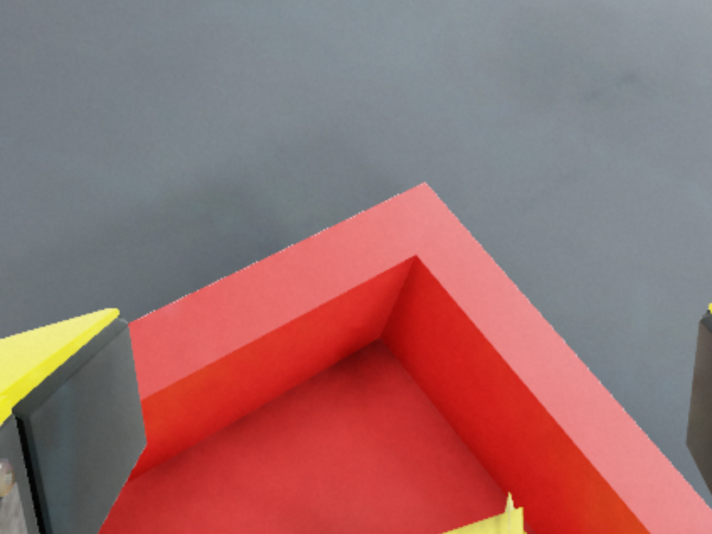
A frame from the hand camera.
the point at (660,398) L/R of the gripper: right
sensor-to-point at (167,369) distance: 23 cm
lateral correction for the point at (598,9): right: 10 cm
left/right shift for the point at (167,369): left: 7 cm
